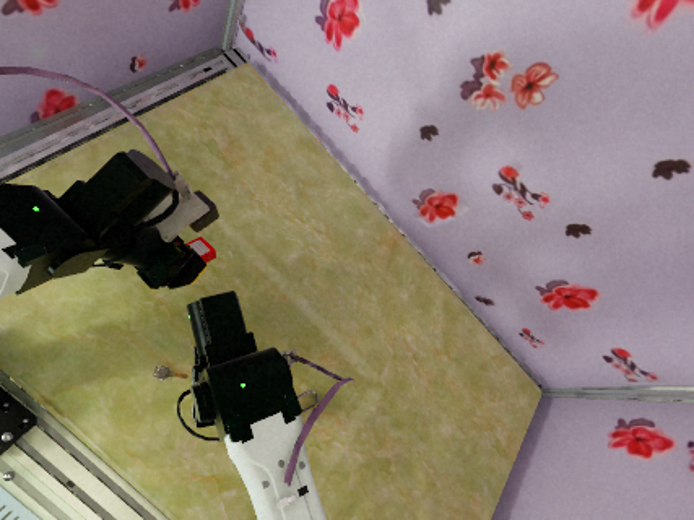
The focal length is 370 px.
* **d_depth(pixel [454, 298], pixel [559, 98]):** 37 cm.
* **farther target (pixel [550, 186], pixel [291, 164]):** Pixel [291, 164].
* **Euclidean distance pixel [291, 164] to pixel [688, 371]:** 91 cm.
* **pixel [252, 372] camera distance:** 34 cm.
* **range to pixel [688, 371]:** 72 cm.
* **pixel [512, 46] z distance from camera:** 56 cm.
* **3D dist pixel [454, 298] to pixel [550, 186]:** 37 cm.
